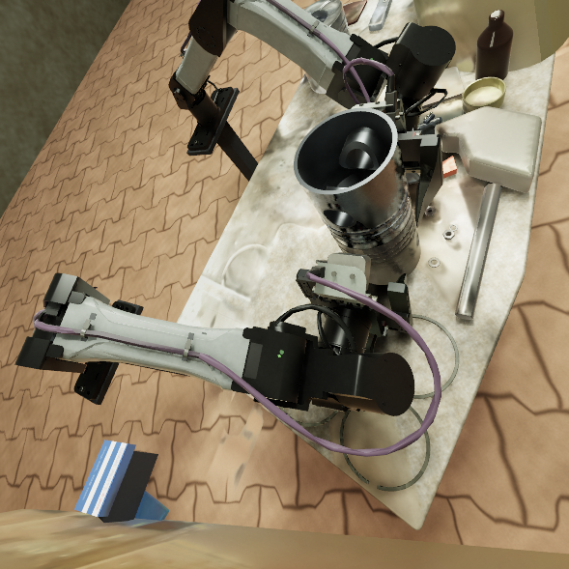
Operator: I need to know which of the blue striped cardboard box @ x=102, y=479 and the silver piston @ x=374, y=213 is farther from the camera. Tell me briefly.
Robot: That would be the blue striped cardboard box.
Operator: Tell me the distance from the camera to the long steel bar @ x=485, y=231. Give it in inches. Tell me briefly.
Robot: I'd estimate 17.6 inches.
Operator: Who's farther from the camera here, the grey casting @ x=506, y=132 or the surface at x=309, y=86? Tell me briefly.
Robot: That would be the surface at x=309, y=86.
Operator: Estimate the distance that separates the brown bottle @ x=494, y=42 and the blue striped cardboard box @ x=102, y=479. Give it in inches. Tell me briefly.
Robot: I'd say 53.0 inches.
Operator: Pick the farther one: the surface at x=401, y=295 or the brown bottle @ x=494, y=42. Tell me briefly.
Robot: Looks like the brown bottle @ x=494, y=42.
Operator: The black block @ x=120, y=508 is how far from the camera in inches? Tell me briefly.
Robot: The black block @ x=120, y=508 sits about 38.7 inches away.
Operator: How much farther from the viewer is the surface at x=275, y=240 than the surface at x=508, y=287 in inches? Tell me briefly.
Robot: That's about 7.8 inches.
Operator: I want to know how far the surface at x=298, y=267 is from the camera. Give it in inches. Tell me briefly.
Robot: That's 22.9 inches.
